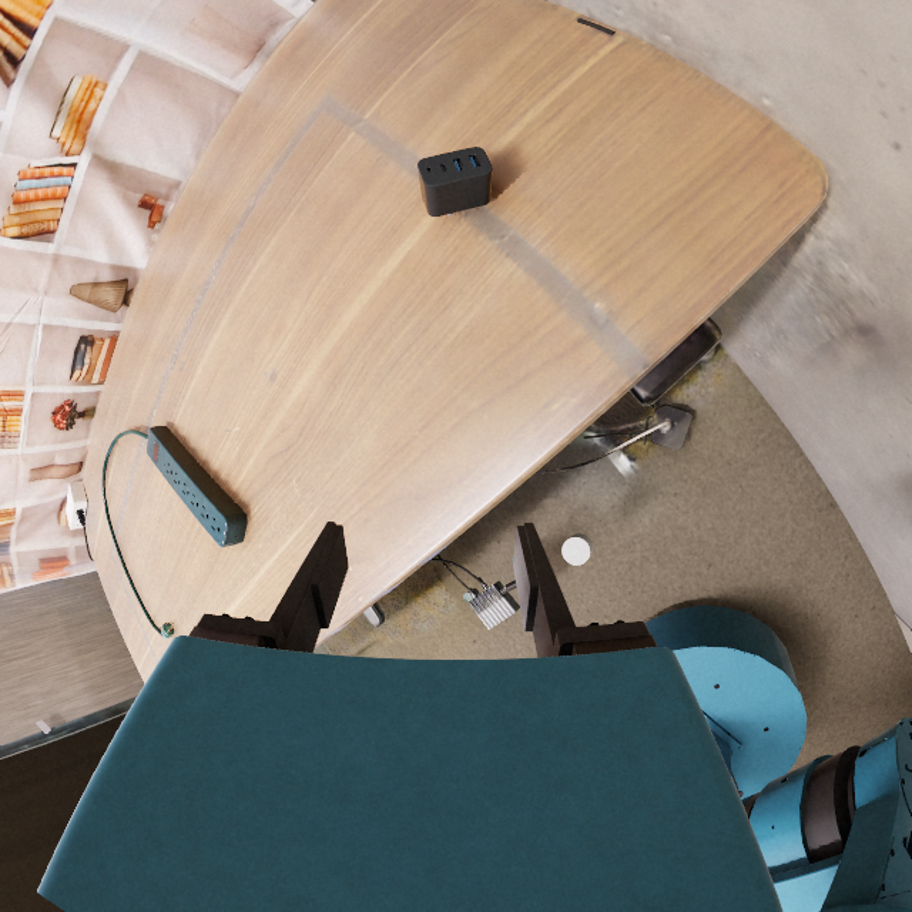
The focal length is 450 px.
Up or down relative to the camera picture to get the arm pointing at the black power adapter? up
Looking at this frame, how far are the fingertips from point (x=868, y=173) (inches)? Round it. about 14 inches
Current distance from fingertips to point (x=365, y=510) (inches)? Round it. about 9 inches
